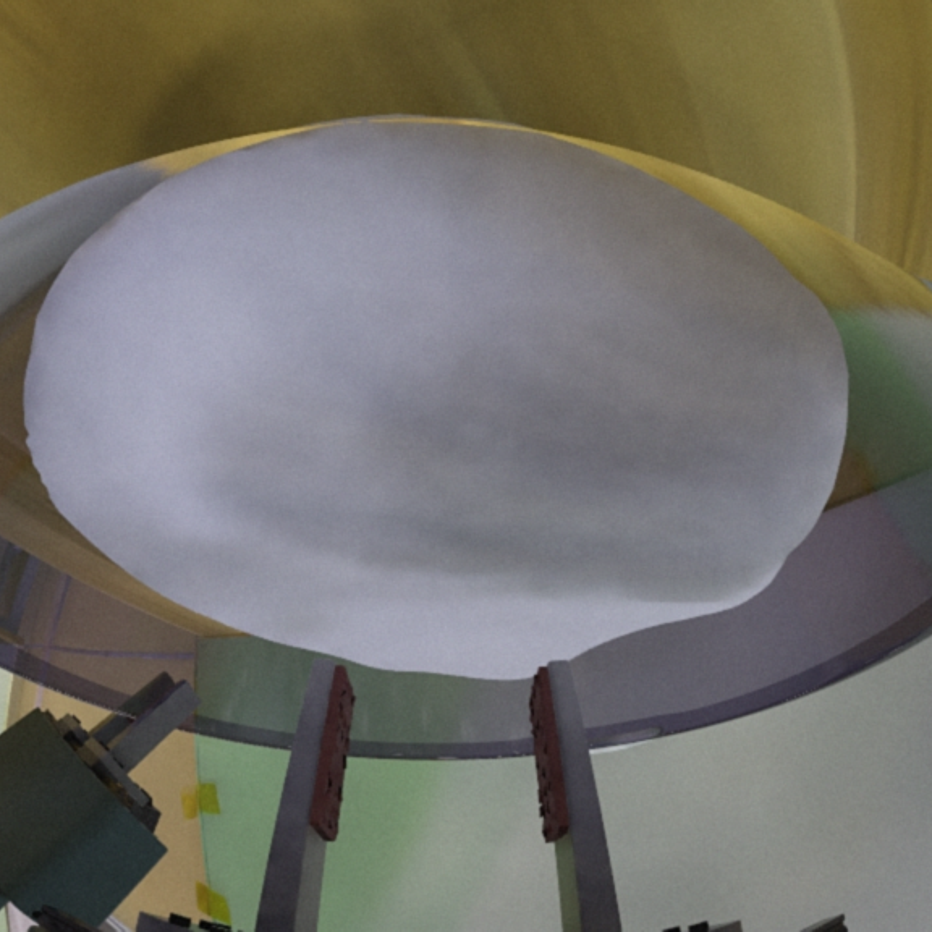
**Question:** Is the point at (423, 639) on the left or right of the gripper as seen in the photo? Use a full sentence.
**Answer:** To line up with the point at (423, 639), the gripper must shift left.

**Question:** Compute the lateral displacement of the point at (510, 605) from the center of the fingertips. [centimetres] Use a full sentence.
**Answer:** Centering the tool tip on the point at (510, 605) calls for a sideways translation of 2.5 centimetres to the right.

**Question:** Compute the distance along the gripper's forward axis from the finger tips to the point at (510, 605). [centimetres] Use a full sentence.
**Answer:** For the fingertips to be even with the point at (510, 605), the arm must advance 5.6 centimetres.

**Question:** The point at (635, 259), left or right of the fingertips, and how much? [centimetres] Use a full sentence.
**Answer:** The left/right displacement of the point at (635, 259) relative to the tool tip is 3.1 centimetres to the right.

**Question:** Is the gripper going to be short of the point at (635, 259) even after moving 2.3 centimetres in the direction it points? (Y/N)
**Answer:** N

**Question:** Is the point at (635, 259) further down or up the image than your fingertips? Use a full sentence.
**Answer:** The point at (635, 259) is further up in the image.

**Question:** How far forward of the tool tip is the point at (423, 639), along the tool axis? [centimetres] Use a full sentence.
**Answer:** Depth-wise, along the approach, the point at (423, 639) lies in front of the fingers by 6.9 centimetres.

